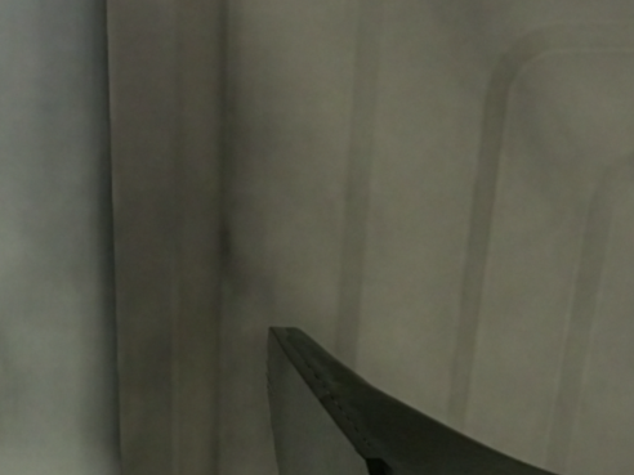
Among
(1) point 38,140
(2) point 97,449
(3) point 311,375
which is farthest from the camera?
(2) point 97,449

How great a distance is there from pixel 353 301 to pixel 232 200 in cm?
3.0

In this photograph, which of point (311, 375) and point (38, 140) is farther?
point (38, 140)

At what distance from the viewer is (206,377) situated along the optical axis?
0.162 metres

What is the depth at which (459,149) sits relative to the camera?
15.7cm

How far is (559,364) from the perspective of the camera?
0.582ft

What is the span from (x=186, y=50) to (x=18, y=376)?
7.2 centimetres

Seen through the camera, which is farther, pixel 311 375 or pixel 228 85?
pixel 228 85

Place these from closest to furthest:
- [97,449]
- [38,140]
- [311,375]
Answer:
[311,375] < [38,140] < [97,449]

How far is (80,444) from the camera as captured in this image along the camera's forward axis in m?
0.168

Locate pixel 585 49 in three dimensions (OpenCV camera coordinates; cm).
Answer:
(4.5, -3.2, 15.6)

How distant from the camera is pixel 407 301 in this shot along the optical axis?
0.166 metres

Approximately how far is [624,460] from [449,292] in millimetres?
54

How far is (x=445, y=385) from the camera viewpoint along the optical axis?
174mm

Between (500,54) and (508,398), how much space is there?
0.068m

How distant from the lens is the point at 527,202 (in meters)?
0.164

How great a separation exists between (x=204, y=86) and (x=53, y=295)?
1.92 inches

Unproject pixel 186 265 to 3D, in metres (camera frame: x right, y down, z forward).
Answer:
(-0.022, 0.005, 0.146)

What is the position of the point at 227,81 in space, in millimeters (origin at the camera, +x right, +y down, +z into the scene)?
(-15, -26, 147)

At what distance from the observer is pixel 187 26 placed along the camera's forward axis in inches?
5.24

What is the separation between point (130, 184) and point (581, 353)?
0.307ft

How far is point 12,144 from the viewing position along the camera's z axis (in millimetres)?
145

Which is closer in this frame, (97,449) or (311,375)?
(311,375)
